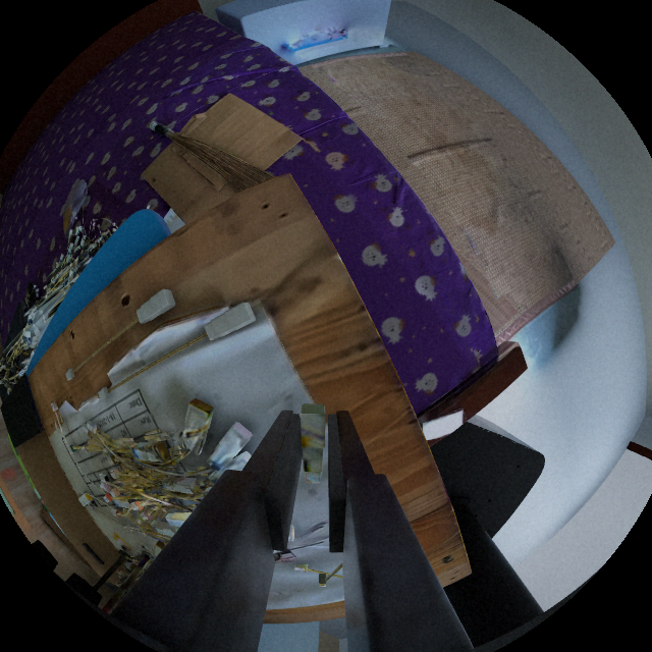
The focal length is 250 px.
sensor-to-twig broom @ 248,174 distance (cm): 41.9
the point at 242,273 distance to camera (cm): 13.7
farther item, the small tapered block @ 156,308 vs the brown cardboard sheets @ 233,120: brown cardboard sheets
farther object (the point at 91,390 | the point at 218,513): point at 91,390
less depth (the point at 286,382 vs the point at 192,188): point at 286,382
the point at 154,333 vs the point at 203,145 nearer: point at 154,333
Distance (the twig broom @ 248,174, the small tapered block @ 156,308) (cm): 41.1
